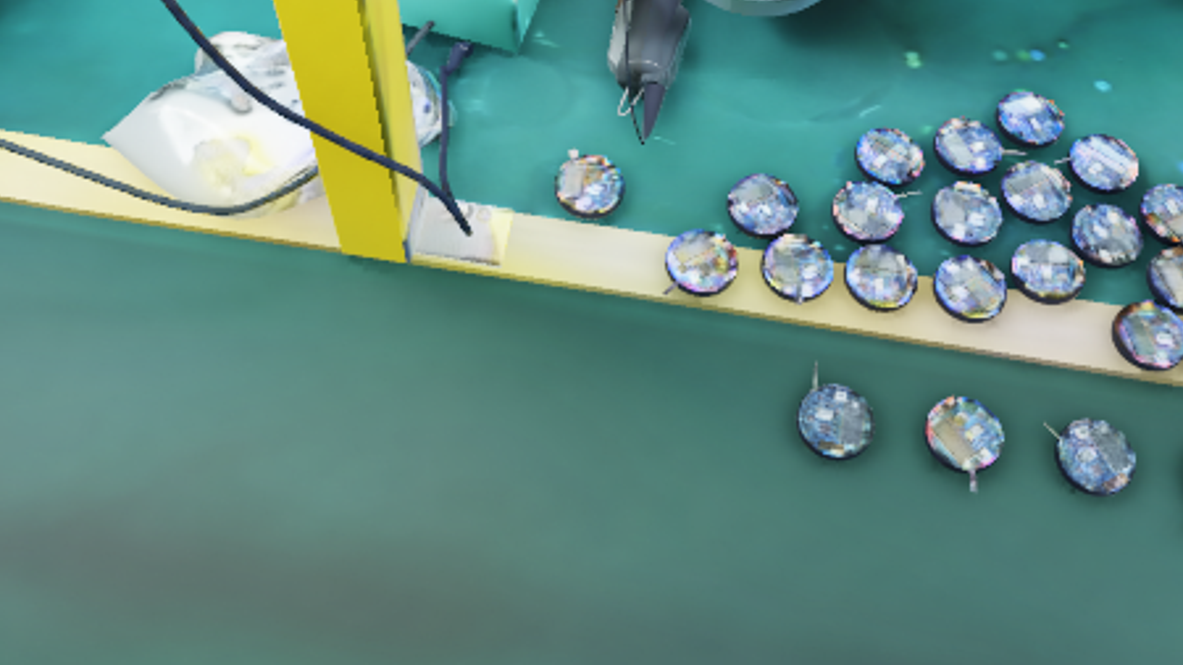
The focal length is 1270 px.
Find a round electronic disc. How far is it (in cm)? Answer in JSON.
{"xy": [960, 445], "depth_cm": 73.8}
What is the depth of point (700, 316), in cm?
78.9
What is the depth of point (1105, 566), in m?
0.717
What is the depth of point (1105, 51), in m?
0.908
